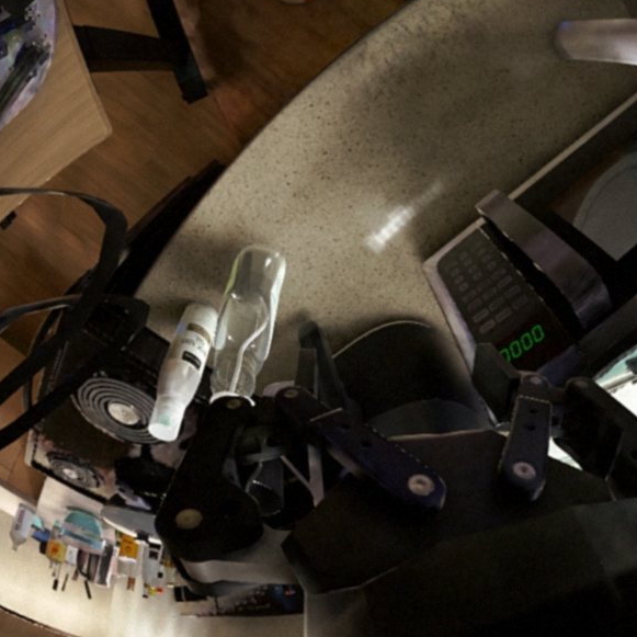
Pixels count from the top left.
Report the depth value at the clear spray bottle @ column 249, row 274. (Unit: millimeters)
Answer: 375 millimeters
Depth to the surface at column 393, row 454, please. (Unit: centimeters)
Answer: 7.8 centimeters
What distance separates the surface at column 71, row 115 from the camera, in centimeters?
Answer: 36.8 centimeters
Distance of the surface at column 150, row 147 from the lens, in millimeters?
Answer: 1128 millimeters
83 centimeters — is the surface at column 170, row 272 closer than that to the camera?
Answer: yes
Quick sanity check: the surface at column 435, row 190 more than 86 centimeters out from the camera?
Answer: no
